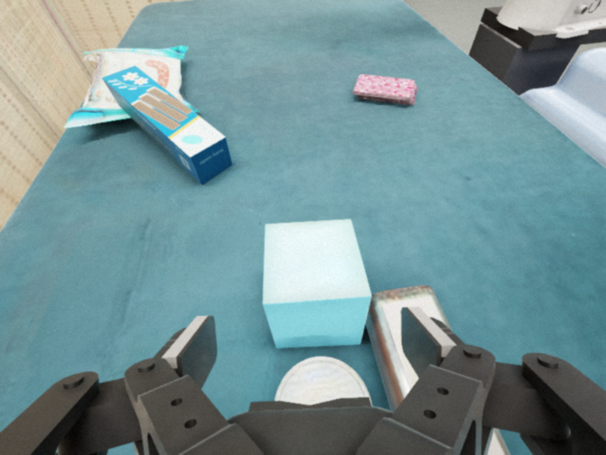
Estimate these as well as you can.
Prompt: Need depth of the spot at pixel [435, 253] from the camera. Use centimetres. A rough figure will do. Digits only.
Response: 29

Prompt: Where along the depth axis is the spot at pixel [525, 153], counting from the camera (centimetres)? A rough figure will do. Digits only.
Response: 39

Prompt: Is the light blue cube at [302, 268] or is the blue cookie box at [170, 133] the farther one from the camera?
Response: blue cookie box

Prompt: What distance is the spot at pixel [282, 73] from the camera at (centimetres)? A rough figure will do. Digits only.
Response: 55

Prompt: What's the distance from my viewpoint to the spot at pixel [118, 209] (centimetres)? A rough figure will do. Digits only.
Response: 35

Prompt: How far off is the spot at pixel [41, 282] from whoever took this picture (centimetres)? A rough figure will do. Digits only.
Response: 29

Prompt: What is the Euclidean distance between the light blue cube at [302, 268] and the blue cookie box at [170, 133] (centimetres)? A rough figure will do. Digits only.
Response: 25

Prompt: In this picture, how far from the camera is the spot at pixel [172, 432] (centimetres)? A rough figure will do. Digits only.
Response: 6

